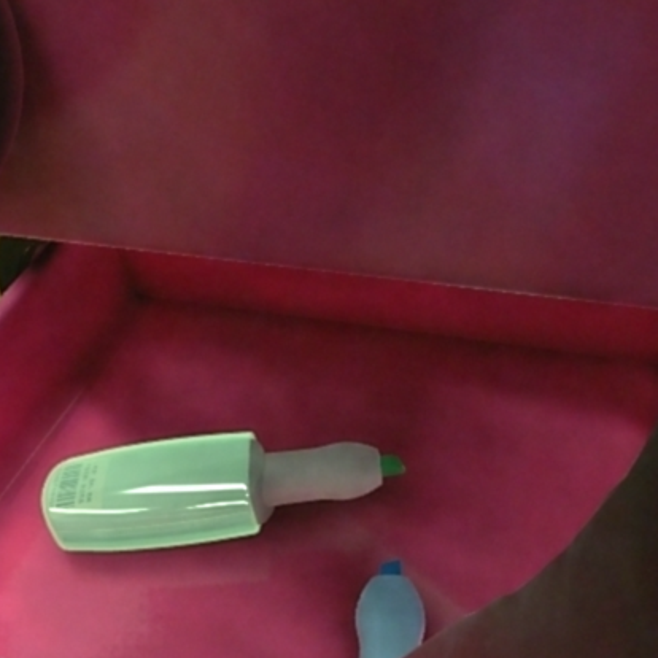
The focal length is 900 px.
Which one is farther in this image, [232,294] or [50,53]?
[232,294]

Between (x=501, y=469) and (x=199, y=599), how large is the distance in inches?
2.93

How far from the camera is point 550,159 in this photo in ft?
0.229

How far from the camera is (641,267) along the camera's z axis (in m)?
0.073

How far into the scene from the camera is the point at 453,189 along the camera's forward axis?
0.074m

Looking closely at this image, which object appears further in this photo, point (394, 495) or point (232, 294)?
point (232, 294)

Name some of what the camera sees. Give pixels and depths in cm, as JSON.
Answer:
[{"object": "green highlighter", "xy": [175, 482], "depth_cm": 19.3}]

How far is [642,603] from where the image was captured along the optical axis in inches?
1.32

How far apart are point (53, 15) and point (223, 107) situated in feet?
0.052

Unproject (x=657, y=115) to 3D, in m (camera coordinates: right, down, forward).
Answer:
(0.023, -0.015, 0.065)

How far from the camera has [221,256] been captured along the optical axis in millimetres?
87

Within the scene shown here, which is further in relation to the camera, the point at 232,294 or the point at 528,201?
the point at 232,294

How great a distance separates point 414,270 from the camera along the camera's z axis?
0.081 m

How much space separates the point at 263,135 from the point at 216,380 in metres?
0.168

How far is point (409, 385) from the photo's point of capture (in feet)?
0.760

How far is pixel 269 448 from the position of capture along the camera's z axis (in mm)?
219

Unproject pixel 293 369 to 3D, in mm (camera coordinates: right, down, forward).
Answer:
(-10, 11, 241)
